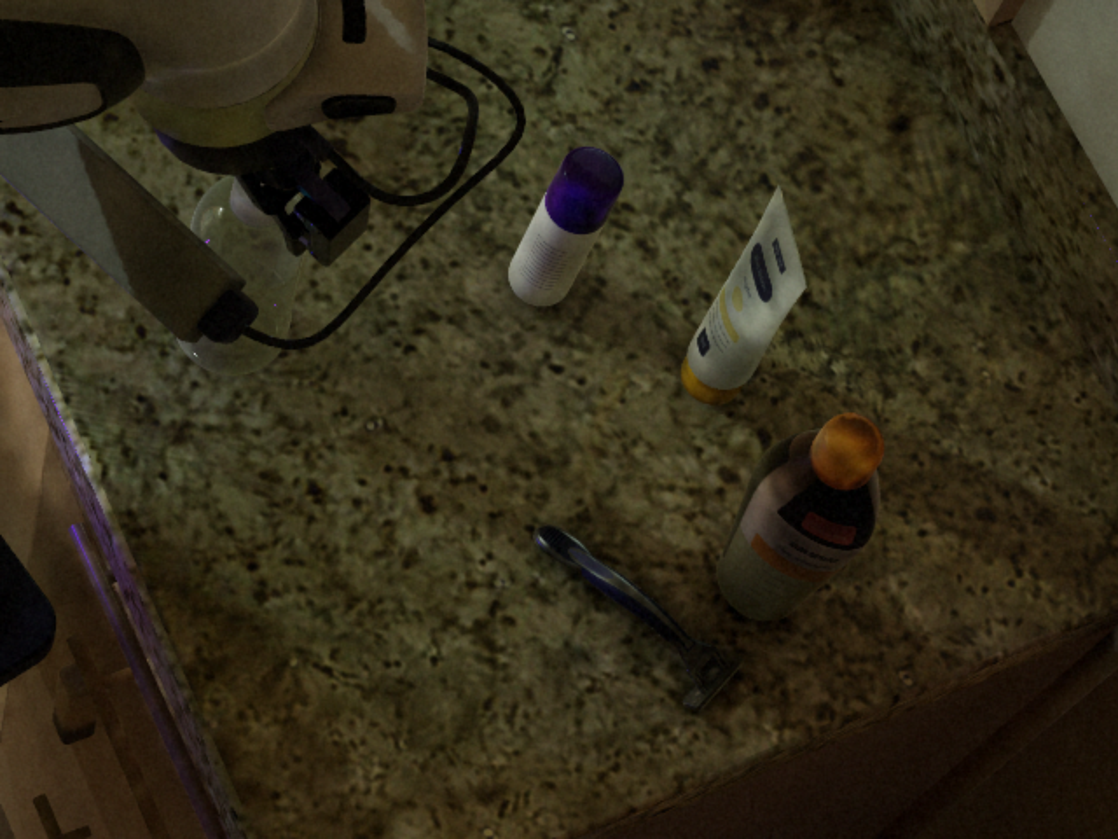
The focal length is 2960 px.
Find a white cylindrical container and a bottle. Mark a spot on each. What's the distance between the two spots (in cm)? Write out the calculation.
White cylindrical container: at (533, 282), depth ≈ 159.2 cm
Bottle: at (825, 521), depth ≈ 143.9 cm
Gap across the image ≈ 19.3 cm
Depth gap = 159.2 - 143.9 = 15.3 cm
Straight-line distance = sqrt(gap across the image^2 + depth gap^2) = sqrt(19.3^2 + 15.3^2) = 24.6 cm
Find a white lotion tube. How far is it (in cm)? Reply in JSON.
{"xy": [739, 334], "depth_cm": 154.0}
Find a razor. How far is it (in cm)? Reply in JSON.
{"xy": [603, 575], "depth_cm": 153.6}
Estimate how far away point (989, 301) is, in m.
1.69
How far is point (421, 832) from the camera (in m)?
1.47
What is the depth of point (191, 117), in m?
1.21
